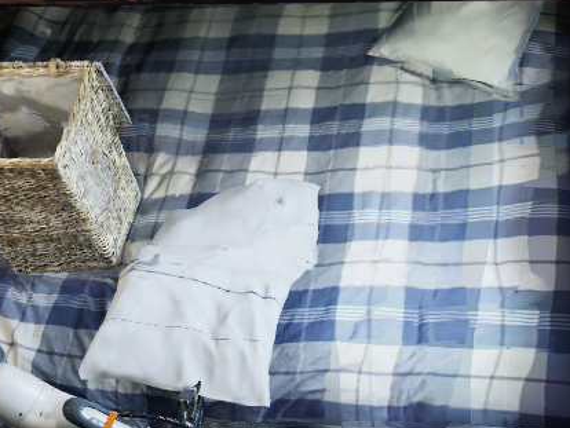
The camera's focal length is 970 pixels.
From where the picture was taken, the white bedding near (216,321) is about 7.7ft away.
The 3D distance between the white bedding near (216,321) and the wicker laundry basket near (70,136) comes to 1.8ft.
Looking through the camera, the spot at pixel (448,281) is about 7.9ft away.
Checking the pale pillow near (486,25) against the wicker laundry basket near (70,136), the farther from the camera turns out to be the pale pillow.
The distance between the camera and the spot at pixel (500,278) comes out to 7.8ft.
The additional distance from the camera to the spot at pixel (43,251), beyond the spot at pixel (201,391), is 1.2ft.
